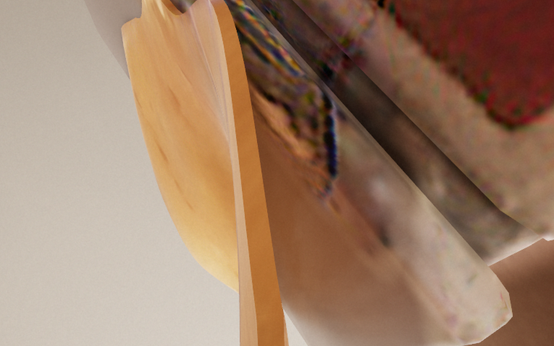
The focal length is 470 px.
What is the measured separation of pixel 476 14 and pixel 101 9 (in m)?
0.29

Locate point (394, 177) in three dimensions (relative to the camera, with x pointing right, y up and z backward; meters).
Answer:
(0.031, -0.001, -0.125)

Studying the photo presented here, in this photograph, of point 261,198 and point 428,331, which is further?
point 428,331

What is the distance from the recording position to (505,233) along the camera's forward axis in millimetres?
112

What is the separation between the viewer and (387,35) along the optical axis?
11.1 cm

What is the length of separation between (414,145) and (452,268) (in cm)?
3.2

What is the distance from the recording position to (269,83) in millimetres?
135

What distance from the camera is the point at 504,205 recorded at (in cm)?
10.4

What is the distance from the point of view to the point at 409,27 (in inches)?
4.21

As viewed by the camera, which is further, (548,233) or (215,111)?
(215,111)

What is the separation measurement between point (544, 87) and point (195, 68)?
10.4cm

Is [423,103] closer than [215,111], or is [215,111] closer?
[423,103]

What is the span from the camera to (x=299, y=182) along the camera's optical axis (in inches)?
5.89

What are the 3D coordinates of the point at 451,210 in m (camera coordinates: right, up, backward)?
(0.046, -0.010, -0.124)

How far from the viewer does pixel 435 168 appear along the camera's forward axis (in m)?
0.12

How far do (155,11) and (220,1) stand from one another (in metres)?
0.09

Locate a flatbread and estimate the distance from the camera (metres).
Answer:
(230,224), 0.274 metres

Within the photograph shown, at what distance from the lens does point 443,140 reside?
10.9cm
